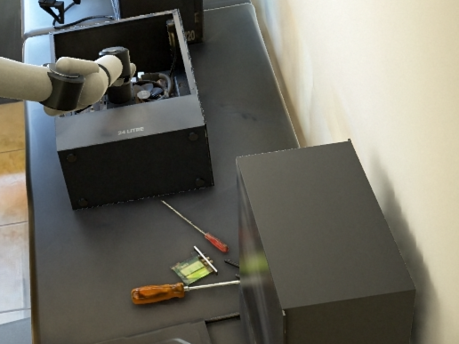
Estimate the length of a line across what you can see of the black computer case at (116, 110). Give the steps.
Actual span ≈ 31.8 cm
Edges: (55, 122), (200, 96)
Apparent span = sqrt((200 - 55)^2 + (122 - 96)^2) = 147 px
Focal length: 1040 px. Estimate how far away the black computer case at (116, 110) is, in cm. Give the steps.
Distance from the camera = focal length * actual span / apparent span = 1040 * 31.8 / 147 = 225.0 cm
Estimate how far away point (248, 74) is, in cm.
259.2
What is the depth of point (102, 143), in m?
2.177
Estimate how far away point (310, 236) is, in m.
1.597
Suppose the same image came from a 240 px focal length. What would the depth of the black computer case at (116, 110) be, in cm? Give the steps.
Distance from the camera = focal length * actual span / apparent span = 240 * 31.8 / 147 = 51.9 cm
